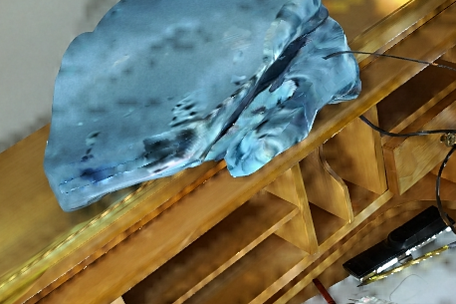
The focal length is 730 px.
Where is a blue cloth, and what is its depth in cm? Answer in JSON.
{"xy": [154, 61], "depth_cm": 74.3}
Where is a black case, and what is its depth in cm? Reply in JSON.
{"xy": [420, 223], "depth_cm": 115.8}
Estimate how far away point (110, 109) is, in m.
0.73
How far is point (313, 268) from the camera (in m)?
1.16
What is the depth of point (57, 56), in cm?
90.7
